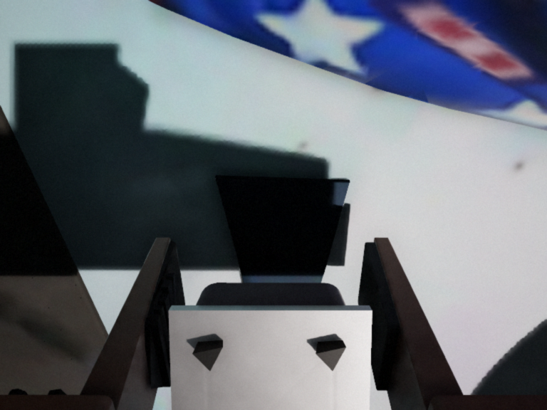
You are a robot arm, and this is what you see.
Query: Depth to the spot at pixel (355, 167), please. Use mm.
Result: 155 mm
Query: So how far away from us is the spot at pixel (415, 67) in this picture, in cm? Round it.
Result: 12 cm
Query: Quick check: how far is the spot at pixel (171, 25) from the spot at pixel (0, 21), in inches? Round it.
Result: 2 in
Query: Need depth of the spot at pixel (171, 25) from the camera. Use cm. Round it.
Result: 13 cm
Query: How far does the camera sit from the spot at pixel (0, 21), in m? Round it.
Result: 0.13 m
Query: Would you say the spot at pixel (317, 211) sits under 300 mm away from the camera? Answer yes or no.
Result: yes
